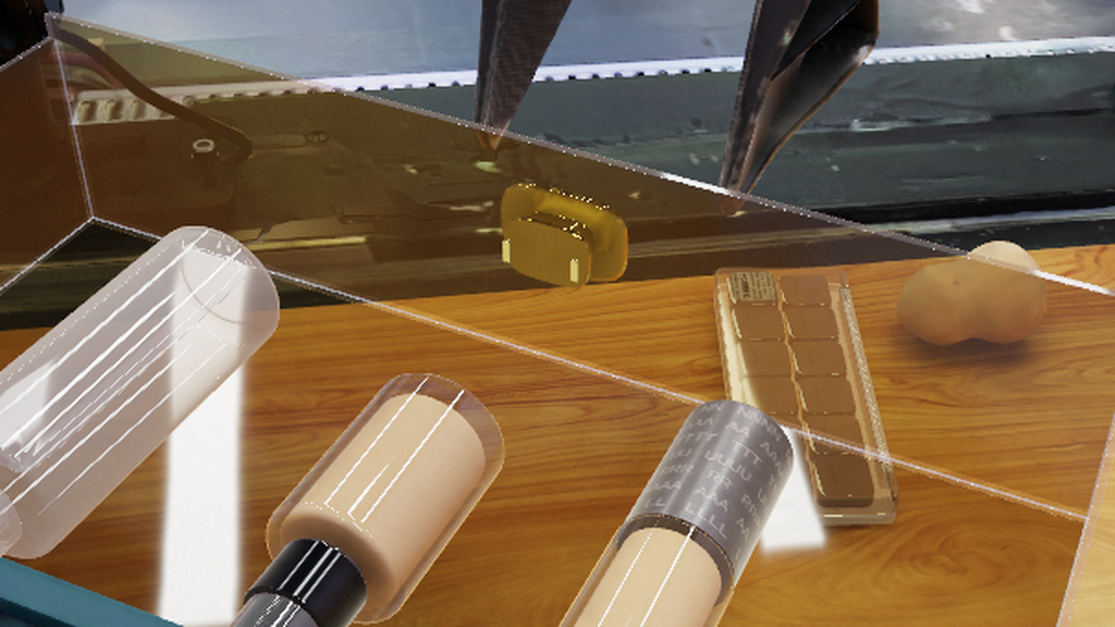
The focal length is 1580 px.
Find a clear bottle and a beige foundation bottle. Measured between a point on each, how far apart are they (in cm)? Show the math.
Clear bottle: pixel (91, 377), depth ≈ 38.6 cm
Beige foundation bottle: pixel (324, 545), depth ≈ 35.7 cm
Gap across the image ≈ 7.3 cm
Depth gap = 38.6 − 35.7 = 2.9 cm
Distance = √(gap across the image² + depth gap²) = √(7.3² + 2.9²) = 7.9 cm
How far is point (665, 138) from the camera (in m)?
0.72
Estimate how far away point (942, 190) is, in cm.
70.3
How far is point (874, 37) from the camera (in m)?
0.48
